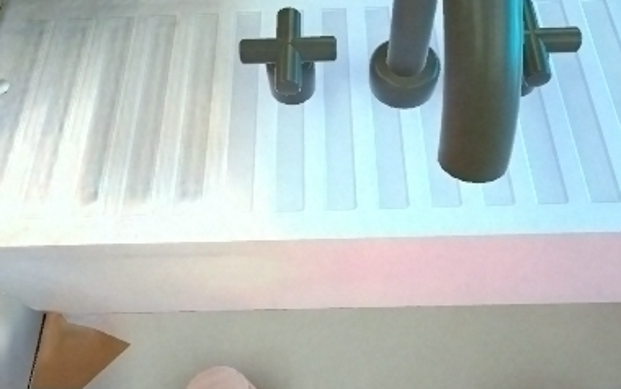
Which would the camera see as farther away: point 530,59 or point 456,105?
Point 530,59
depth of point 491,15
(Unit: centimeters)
Approximately 9.4 cm
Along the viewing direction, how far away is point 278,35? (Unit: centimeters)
Approximately 19.7 cm
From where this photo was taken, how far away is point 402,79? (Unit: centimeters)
Approximately 19.9 cm
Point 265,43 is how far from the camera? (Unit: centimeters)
Approximately 19.3 cm
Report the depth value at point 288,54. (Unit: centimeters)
Approximately 19.1 cm
